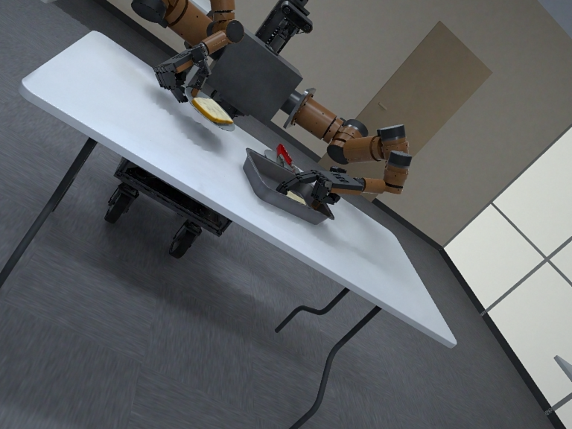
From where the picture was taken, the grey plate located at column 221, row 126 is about 1.60 m away.
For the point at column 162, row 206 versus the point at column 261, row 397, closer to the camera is the point at column 261, row 397.
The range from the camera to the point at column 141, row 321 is 1.90 m.
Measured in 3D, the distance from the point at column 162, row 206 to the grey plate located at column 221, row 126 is 1.19 m.
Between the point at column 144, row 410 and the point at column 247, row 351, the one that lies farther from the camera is the point at column 247, row 351.
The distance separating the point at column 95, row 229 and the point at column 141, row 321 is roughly 0.51 m.
